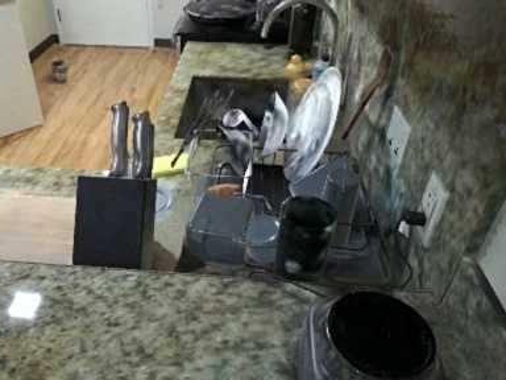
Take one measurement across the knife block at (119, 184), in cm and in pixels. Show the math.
Actual span ~ 15.0 cm
Edge pixels: (78, 181), (156, 187)
Span in pixels = sqrt((156 - 78)**2 + (187 - 181)**2) = 78 px
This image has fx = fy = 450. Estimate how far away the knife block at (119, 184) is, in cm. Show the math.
Depth = focal length * actual span / span in pixels = 450 * 15.0 / 78 = 86.5 cm
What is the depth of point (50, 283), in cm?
73.9
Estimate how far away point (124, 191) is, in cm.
80.4
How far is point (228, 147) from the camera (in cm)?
116.0
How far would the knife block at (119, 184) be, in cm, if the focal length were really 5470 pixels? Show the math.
Depth = focal length * actual span / span in pixels = 5470 * 15.0 / 78 = 1051.9 cm
